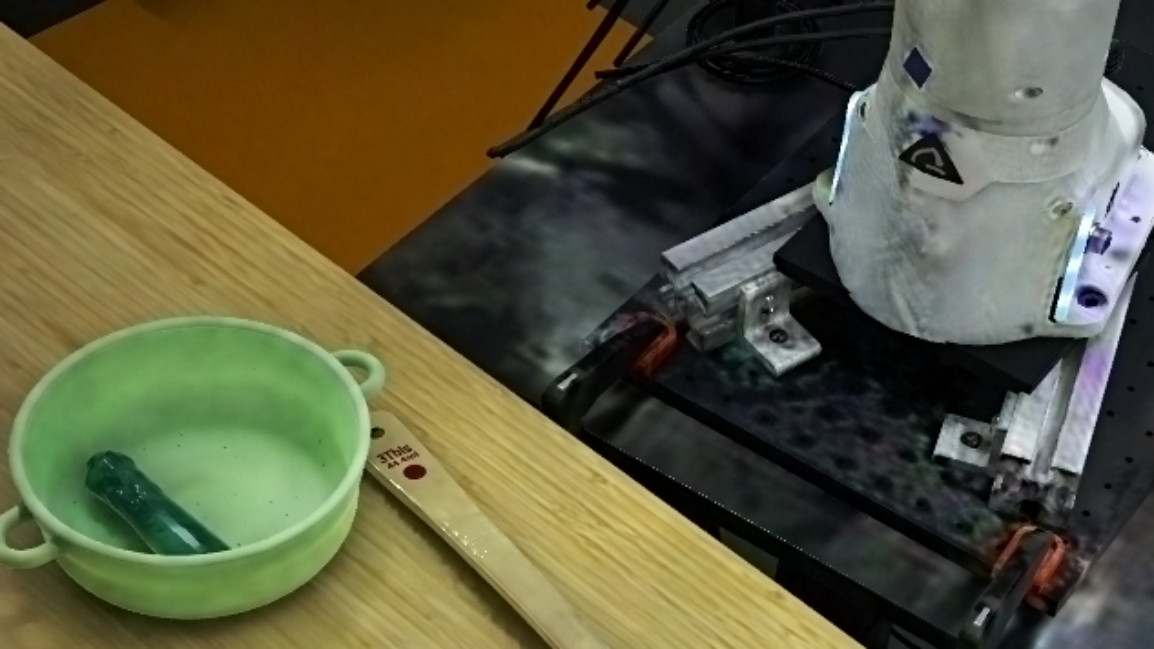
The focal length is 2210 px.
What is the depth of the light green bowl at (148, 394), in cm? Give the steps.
Actual size ~ 15.5 cm
Edge pixels: (12, 425), (357, 503)
Apparent size = sqrt((357 - 12)**2 + (503 - 425)**2) = 354 px
Depth = focal length * actual size / apparent size = 2210 * 15.5 / 354 = 96.8 cm
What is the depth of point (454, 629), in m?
1.009
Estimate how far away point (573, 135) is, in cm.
136.2
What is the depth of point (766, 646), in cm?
102.6
